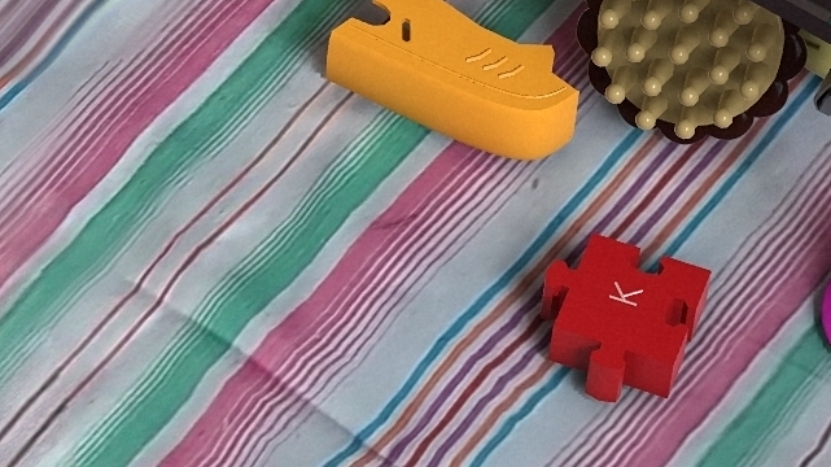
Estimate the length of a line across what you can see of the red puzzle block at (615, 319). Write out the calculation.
Actual span ≈ 4.6 cm
Opposite edges: (591, 396), (638, 247)
Span in pixels = √((638 - 591)² + (396 - 247)²) = 156 px
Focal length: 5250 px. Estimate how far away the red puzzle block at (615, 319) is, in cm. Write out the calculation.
Distance from the camera = focal length · actual span / span in pixels = 5250 · 4.6 / 156 = 154.8 cm
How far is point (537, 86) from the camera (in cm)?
152.0
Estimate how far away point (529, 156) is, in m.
1.530
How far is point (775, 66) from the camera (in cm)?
151.8
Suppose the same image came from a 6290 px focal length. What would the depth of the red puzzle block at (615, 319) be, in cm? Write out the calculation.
Distance from the camera = focal length · actual span / span in pixels = 6290 · 4.6 / 156 = 185.5 cm
